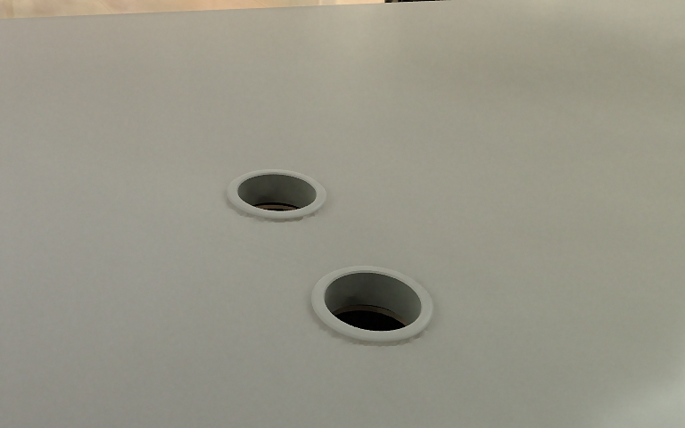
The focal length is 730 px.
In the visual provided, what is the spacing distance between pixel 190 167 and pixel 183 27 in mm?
331

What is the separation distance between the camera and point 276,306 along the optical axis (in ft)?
1.224

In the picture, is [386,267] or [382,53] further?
[382,53]

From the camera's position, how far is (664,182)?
548mm

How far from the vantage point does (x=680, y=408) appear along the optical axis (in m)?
0.335

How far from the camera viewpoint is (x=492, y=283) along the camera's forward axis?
410 millimetres

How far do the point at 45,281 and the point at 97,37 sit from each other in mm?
416

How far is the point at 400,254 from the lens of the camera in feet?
1.400

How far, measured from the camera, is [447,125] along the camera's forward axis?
606 millimetres

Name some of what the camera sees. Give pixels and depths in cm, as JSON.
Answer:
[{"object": "table cable grommet", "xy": [339, 287], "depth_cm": 40.0}]

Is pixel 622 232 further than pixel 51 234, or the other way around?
pixel 622 232

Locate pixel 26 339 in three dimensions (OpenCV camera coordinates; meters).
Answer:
(-0.146, 0.058, 0.335)

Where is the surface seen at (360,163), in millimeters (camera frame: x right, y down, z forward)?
(13, -37, 527)

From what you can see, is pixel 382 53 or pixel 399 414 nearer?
pixel 399 414

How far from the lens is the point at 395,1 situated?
4.734 ft

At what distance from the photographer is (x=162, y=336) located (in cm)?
34.5

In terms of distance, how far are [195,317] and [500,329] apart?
0.508 feet

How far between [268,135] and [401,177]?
112 millimetres
